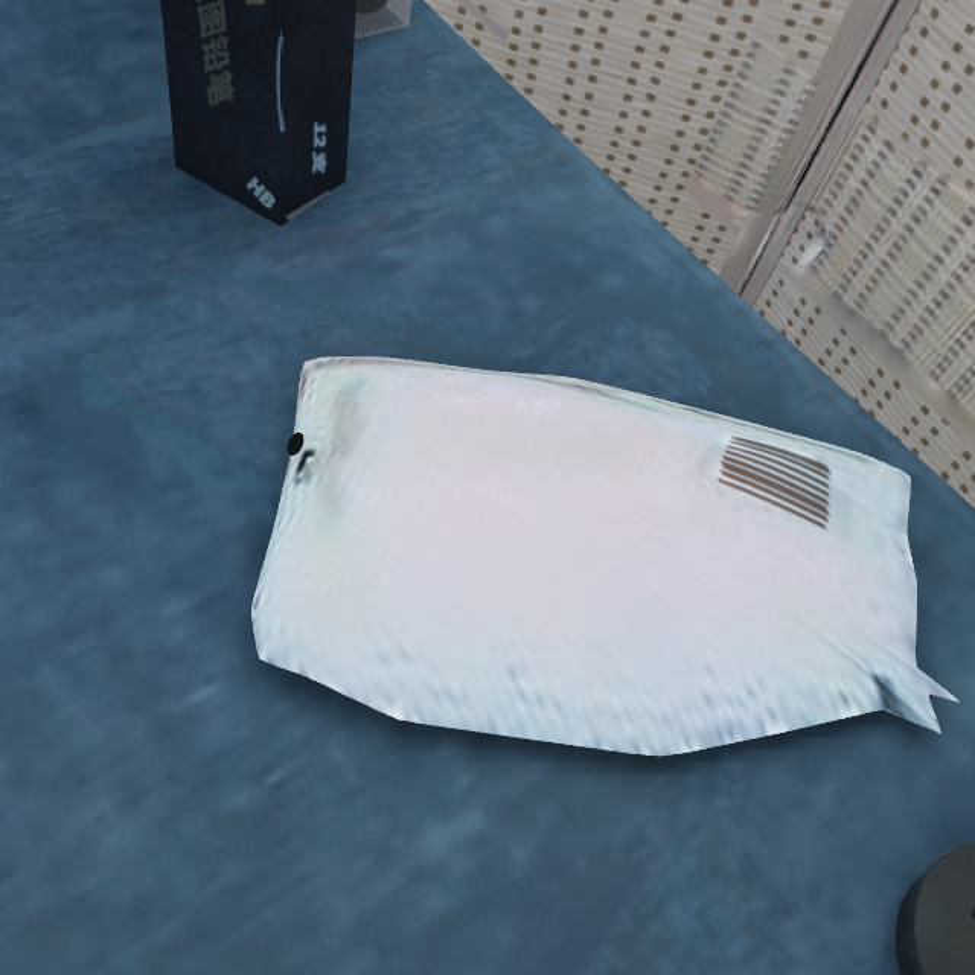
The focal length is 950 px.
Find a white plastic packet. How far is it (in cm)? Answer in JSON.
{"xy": [523, 616], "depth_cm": 23.4}
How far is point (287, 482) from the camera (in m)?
0.255
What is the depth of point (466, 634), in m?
0.231
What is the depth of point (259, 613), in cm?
23.3
